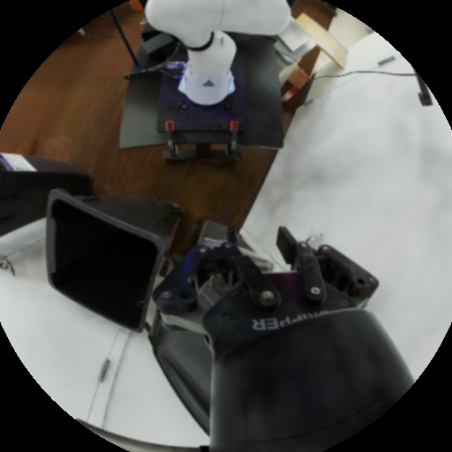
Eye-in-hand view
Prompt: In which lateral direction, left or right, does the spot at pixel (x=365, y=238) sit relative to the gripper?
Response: Right.

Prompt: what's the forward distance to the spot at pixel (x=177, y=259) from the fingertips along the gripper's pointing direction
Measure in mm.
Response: About 240 mm.

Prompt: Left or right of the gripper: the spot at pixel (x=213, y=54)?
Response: Left.

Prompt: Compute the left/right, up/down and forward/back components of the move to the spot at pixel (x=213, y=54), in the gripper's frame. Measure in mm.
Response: Left 56 mm, up 314 mm, forward 184 mm.

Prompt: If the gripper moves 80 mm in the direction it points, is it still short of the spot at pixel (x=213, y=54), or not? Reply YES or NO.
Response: YES.

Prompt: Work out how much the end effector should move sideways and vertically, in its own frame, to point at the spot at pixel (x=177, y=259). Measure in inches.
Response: Left 6.6 in, down 7.7 in.

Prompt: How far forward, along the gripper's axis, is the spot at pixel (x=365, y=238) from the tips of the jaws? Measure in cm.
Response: About 17.5 cm.

